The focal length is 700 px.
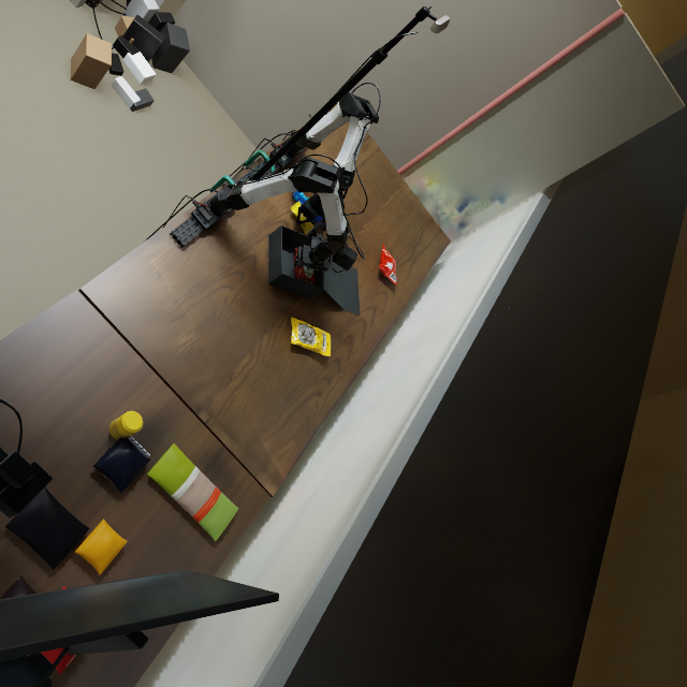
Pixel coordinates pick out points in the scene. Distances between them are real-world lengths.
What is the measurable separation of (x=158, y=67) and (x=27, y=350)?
83.86 inches

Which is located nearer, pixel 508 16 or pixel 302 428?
pixel 302 428

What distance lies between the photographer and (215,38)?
341.8 cm

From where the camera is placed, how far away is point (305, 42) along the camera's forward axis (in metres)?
3.228

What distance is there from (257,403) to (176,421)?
29.6cm

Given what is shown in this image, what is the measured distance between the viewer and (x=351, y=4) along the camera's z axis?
3.032m

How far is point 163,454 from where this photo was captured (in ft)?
6.297

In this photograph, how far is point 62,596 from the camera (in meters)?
1.353

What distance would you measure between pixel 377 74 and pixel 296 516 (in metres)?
2.075

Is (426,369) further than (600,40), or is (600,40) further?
(600,40)

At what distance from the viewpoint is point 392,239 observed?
2965 millimetres

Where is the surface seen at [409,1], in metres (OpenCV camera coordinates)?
(0.274, -1.421, 2.919)

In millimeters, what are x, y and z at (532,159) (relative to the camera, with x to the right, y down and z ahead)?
(835, -811, 3095)

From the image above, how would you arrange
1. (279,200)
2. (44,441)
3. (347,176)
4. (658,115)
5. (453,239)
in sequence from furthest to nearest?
1. (453,239)
2. (658,115)
3. (279,200)
4. (347,176)
5. (44,441)

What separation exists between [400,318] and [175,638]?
1.614m

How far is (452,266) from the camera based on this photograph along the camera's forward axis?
3.169m

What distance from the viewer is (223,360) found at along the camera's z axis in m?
2.183

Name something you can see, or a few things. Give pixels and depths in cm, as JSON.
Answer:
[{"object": "yellow candy bag", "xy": [313, 336], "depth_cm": 243.4}]
